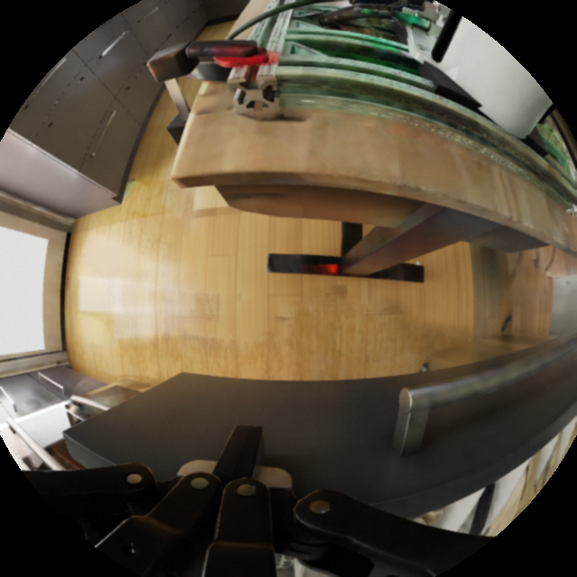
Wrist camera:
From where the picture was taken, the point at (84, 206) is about 87.8 centimetres away.
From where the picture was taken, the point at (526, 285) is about 83.4 centimetres away.
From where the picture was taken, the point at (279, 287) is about 91.3 centimetres away.
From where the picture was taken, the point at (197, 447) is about 8.6 centimetres away.
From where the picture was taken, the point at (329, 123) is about 14.3 centimetres away.
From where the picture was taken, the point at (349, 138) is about 14.2 centimetres away.
